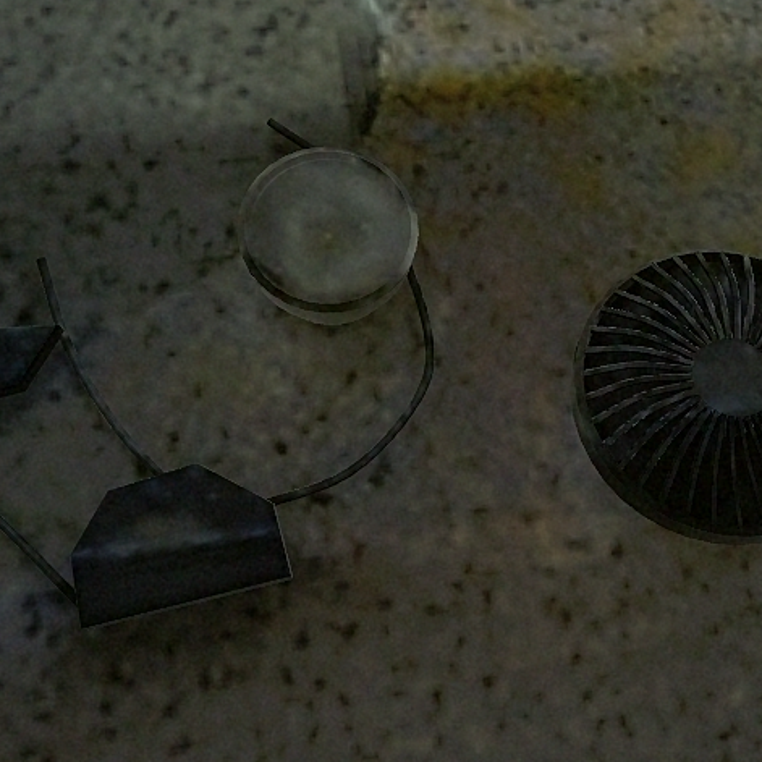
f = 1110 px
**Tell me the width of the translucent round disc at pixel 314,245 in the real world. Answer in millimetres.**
120 mm

